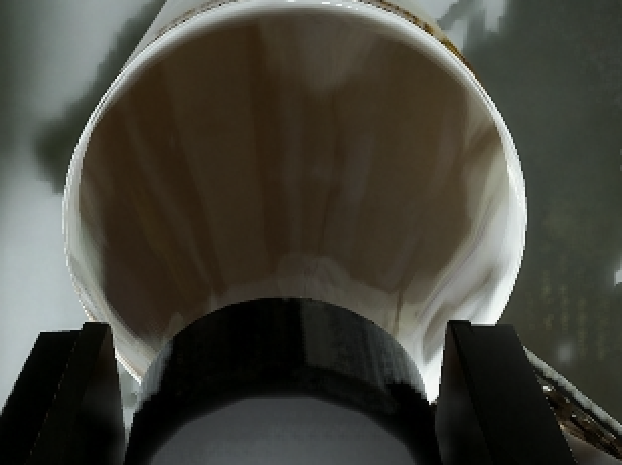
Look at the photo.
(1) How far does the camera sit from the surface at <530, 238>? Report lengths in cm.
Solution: 36.0
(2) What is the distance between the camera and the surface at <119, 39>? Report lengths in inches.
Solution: 12.9
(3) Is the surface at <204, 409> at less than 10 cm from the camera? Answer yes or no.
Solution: yes
